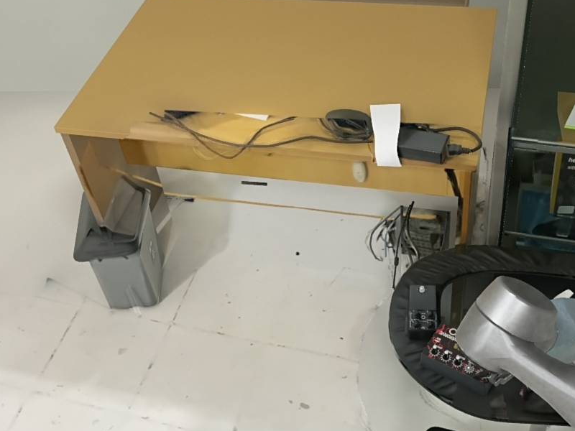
- Distance, the yellow-brown wooden furniture seen at column 299, row 172 to point column 262, row 173?
(A) 0.3 ft
(B) 0.2 ft
- (A) 0.3 ft
- How far is the white paper seen at column 385, row 128 located from the grey trash bin seen at column 113, row 276?
(A) 3.3 ft
(B) 4.6 ft
- (A) 3.3 ft
- Could you work out the distance between the power adapter seen at column 428, row 140 and point column 431, row 194?
(A) 0.5 ft
(B) 1.1 ft
(C) 0.3 ft
(D) 0.7 ft
- (A) 0.5 ft
- Now find how far point column 128, row 283 is from point column 525, row 293.
(A) 4.9 ft
(B) 3.2 ft
- (A) 4.9 ft
- how far between point column 97, row 233 and point column 562, row 351
(A) 2.1 ft
(B) 4.6 ft
- (B) 4.6 ft
- How far from the camera would you say the yellow-brown wooden furniture seen at column 299, row 172 is?
(A) 5.7 ft
(B) 11.0 ft
- (A) 5.7 ft
- Which one is closer up, point column 562, row 351 or the power adapter seen at column 428, row 140?
(A) point column 562, row 351
(B) the power adapter seen at column 428, row 140
- (A) point column 562, row 351
- From the camera, how far is the grey trash bin seen at column 113, row 276?
(A) 10.6 ft
(B) 5.1 ft
(C) 7.3 ft
(D) 3.5 ft
- (C) 7.3 ft
